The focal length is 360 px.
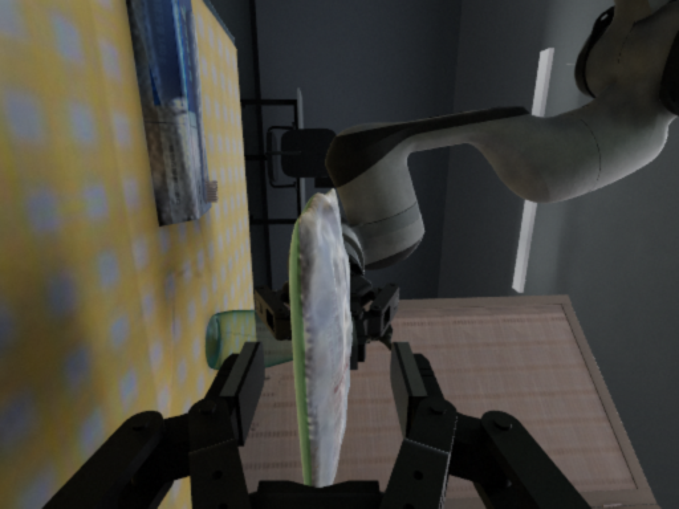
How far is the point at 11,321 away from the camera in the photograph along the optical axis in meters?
0.201

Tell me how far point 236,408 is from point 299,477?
2.833 feet

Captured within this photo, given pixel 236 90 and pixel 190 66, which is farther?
pixel 236 90

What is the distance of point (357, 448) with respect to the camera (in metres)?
0.881

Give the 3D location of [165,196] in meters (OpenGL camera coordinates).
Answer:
(-0.184, 0.061, -0.379)

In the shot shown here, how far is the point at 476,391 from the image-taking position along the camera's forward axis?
96.6 cm

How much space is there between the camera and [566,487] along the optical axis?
0.089 metres

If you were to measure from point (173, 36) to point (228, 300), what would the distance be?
1.477ft

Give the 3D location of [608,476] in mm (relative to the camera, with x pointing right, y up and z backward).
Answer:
(654, -541, -873)

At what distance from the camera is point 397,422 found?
91.6 centimetres

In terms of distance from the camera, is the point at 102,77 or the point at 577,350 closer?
the point at 102,77

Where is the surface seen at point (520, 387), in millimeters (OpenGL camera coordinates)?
(493, -363, -977)

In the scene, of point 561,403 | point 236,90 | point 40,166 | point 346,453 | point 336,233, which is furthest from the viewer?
point 561,403

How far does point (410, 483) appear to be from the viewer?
0.085 metres

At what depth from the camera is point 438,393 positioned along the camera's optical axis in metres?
0.129

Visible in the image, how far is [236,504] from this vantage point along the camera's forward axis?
3.15 inches

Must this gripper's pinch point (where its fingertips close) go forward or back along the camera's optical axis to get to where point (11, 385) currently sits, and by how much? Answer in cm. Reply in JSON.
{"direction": "forward", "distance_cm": 4.2}

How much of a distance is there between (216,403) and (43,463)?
0.641 feet

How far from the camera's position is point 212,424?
0.108 meters

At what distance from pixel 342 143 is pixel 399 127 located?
0.070 metres

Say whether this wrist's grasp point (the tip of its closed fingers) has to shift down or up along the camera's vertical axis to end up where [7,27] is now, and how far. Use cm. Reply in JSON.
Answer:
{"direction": "up", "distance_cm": 17.6}

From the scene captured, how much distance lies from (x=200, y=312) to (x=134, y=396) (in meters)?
0.194

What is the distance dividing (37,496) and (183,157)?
292 mm

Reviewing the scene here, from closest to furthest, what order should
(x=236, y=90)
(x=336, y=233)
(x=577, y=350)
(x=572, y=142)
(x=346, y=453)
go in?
(x=336, y=233)
(x=572, y=142)
(x=236, y=90)
(x=346, y=453)
(x=577, y=350)

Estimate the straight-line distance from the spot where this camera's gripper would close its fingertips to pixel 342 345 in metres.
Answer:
0.045

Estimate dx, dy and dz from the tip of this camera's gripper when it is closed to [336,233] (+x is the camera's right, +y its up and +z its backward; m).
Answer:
(0.004, 0.059, -0.035)

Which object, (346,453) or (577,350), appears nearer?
(346,453)
